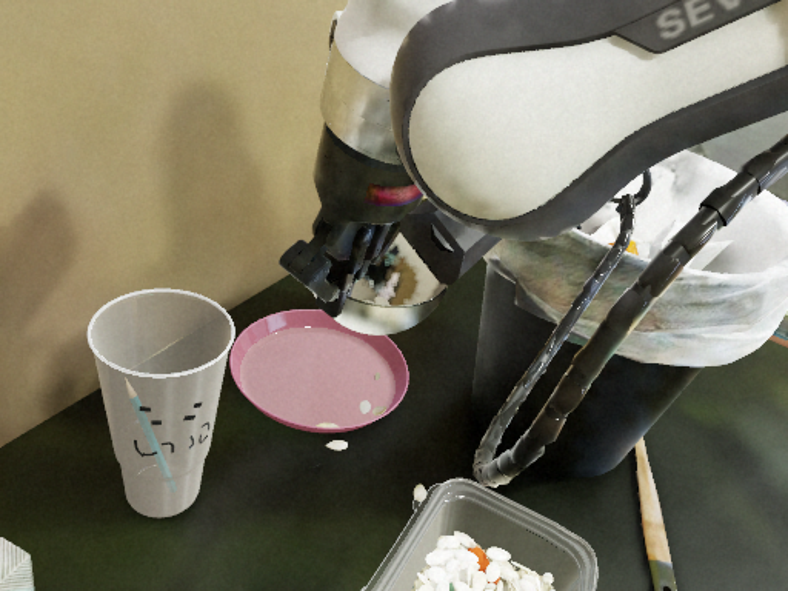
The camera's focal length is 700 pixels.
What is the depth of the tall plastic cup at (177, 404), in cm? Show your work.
Physical size: about 17.3 cm
Edge pixels: (150, 289), (198, 492)
Apparent size = sqrt((198 - 150)^2 + (492 - 289)^2) = 209 px
Distance from the camera = focal length * physical size / apparent size = 700 * 17.3 / 209 = 57.9 cm
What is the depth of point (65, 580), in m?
0.510
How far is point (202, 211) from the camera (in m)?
0.688
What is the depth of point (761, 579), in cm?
63.4
